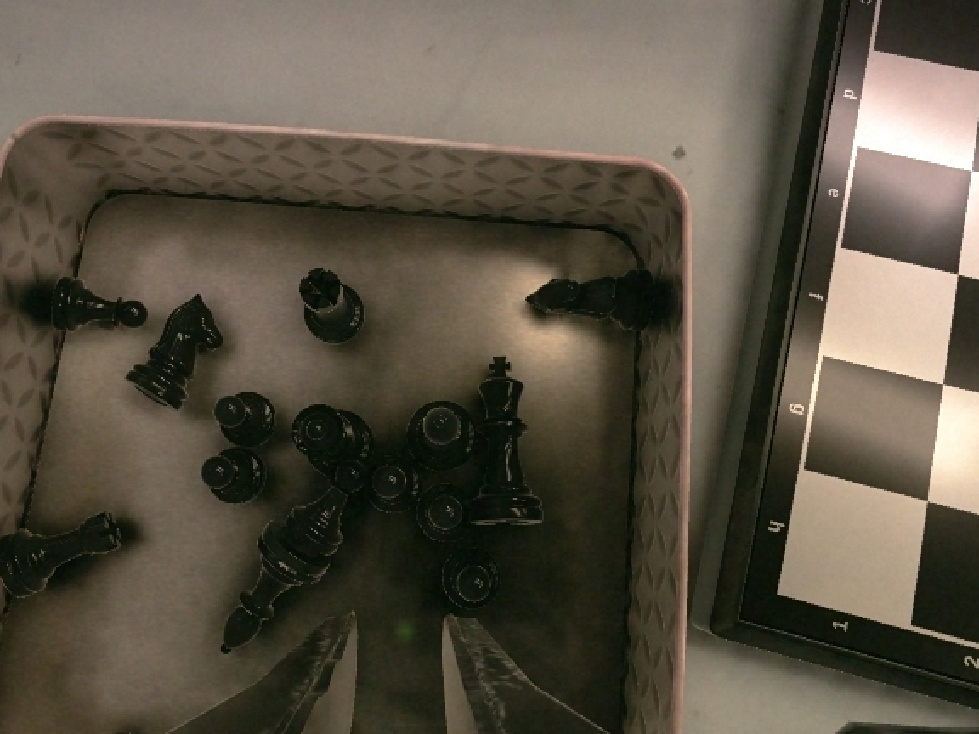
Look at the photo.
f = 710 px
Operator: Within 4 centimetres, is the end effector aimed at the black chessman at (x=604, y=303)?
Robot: Nope.
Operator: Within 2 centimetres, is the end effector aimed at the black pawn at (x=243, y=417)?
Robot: Nope.
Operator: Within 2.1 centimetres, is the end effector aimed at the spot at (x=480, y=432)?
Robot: Nope.
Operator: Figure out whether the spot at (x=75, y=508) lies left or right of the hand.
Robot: left
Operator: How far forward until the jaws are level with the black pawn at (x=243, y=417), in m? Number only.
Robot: 0.072
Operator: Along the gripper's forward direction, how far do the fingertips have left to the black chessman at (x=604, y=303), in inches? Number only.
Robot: 3.8
